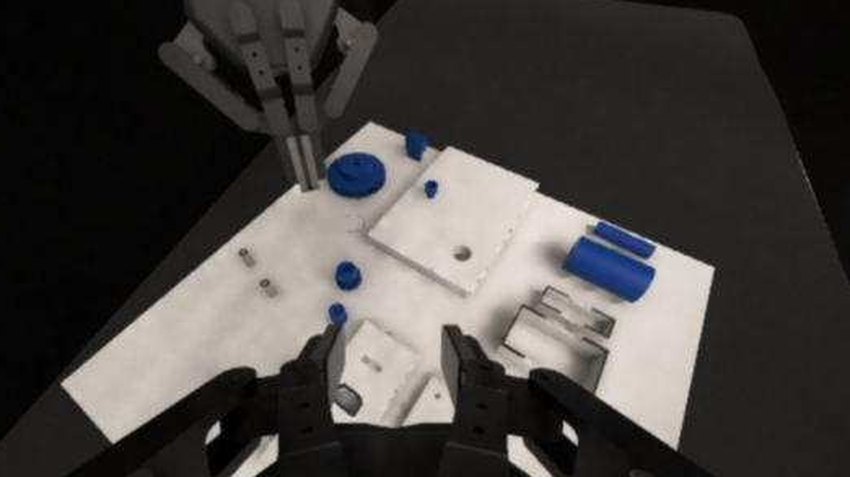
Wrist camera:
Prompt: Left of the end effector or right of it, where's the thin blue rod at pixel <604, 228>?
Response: right

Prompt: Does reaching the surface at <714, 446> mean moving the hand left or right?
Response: right

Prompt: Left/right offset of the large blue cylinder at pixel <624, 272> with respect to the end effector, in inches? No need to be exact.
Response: right by 7 in

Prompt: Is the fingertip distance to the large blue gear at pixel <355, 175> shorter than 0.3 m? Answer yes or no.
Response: yes

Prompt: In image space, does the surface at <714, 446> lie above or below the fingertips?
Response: below

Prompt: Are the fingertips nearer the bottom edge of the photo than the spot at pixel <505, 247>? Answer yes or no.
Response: yes

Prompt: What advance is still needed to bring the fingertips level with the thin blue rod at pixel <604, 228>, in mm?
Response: 161 mm

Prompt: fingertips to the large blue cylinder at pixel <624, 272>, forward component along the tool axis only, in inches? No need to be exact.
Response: 4 in

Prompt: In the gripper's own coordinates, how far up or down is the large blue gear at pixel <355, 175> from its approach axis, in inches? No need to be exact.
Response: up by 4 in

